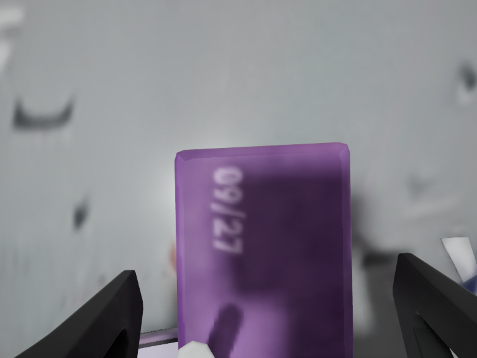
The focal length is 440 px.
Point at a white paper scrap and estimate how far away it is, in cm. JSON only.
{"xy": [465, 261], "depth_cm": 19.9}
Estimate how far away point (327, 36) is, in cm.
21.0
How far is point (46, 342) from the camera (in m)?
0.080
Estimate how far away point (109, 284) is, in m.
0.104
